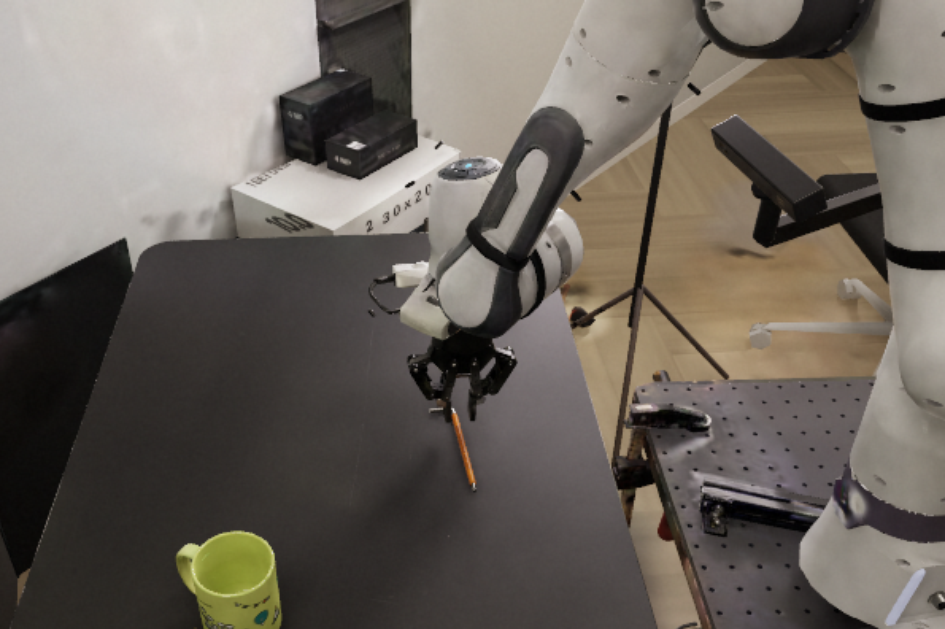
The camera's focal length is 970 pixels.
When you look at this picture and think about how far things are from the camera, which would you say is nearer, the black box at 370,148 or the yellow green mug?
The yellow green mug
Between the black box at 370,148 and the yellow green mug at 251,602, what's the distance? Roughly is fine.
4 ft
